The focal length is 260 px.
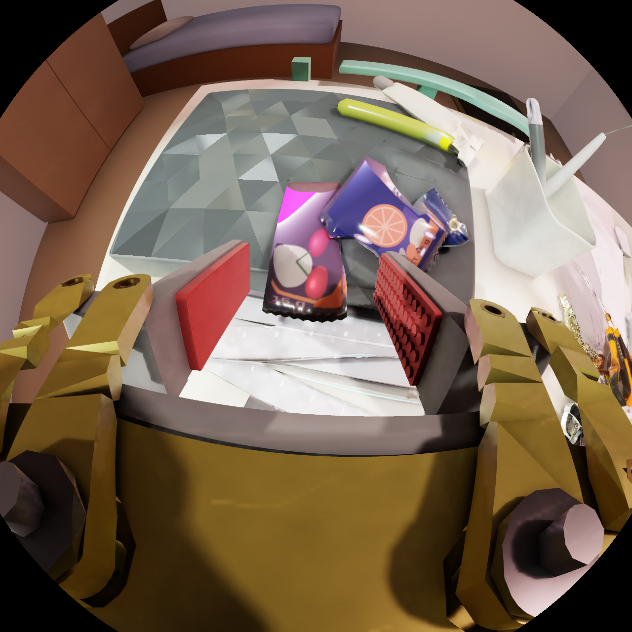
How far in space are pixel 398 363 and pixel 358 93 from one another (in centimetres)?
32.2

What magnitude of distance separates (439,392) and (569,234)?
0.193 m

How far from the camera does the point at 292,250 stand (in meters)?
0.129

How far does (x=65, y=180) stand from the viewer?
0.823 m

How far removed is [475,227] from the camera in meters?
0.199

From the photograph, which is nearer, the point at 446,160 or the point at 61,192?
the point at 446,160

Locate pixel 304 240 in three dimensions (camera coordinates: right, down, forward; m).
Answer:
(-0.006, -0.040, 0.132)

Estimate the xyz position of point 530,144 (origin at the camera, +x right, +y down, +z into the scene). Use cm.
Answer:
(18.4, -14.7, 12.9)

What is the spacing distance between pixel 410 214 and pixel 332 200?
0.148 feet

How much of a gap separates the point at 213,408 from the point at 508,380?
0.035 metres

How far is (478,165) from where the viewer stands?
0.218 m

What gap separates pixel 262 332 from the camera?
0.549 ft

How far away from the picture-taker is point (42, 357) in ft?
0.076

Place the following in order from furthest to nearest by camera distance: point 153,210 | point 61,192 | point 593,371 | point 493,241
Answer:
point 61,192, point 493,241, point 153,210, point 593,371

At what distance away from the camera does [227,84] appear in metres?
0.239

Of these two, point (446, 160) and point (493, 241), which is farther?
point (493, 241)

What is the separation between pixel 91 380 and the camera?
0.019 metres
